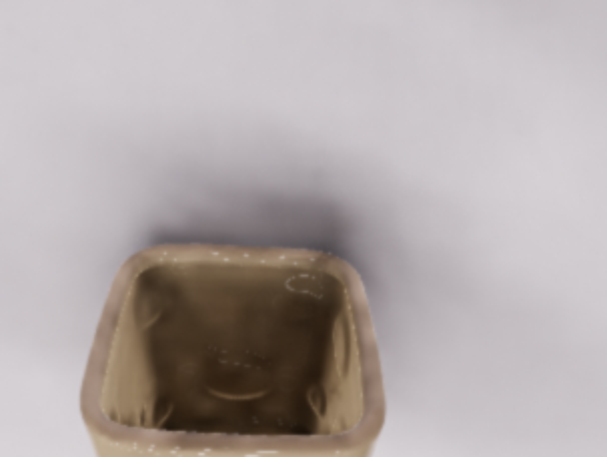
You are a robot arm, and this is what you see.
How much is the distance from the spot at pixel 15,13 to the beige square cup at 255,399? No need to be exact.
19 cm
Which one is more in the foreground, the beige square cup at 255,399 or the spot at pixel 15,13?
the spot at pixel 15,13
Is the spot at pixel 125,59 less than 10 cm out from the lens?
nope
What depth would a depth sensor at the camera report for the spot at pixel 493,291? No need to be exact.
21 cm
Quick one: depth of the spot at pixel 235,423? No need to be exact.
24 cm
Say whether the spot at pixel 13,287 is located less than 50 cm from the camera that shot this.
yep
